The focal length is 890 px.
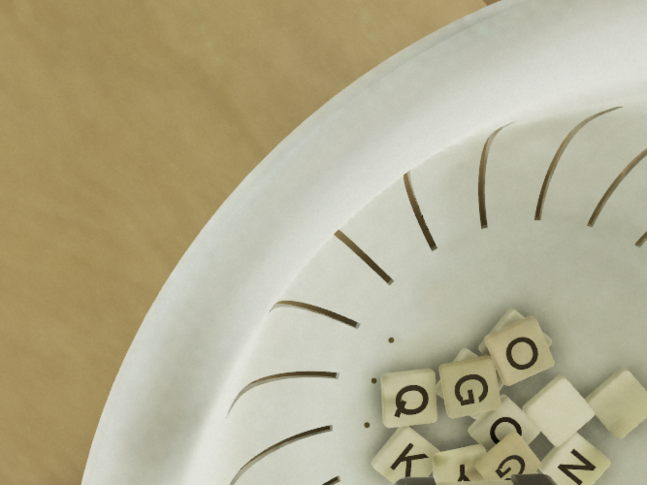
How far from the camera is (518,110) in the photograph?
0.18 metres

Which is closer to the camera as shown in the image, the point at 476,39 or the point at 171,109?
the point at 476,39

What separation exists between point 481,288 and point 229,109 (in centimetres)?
10.9

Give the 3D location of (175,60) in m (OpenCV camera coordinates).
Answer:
(-0.052, -0.063, 0.315)

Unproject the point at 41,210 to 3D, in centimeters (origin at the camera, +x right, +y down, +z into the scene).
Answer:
(-10.0, -1.1, 31.8)

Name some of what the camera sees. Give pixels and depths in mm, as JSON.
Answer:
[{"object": "letter tile", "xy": [523, 344], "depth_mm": 304}]

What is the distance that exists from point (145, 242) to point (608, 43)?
0.658 feet

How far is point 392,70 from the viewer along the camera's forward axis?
16.1 cm

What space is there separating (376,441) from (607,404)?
8.2cm

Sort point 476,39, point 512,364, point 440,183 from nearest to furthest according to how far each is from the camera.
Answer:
point 476,39, point 440,183, point 512,364

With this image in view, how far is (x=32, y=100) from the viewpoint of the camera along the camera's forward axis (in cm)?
31.4

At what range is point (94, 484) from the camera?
0.17 metres

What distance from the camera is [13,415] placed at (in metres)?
0.33

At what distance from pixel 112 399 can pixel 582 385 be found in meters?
0.20

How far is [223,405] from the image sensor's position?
211mm

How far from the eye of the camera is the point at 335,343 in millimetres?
303

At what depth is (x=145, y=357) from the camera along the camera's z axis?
164 mm

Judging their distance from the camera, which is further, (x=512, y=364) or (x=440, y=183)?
(x=512, y=364)
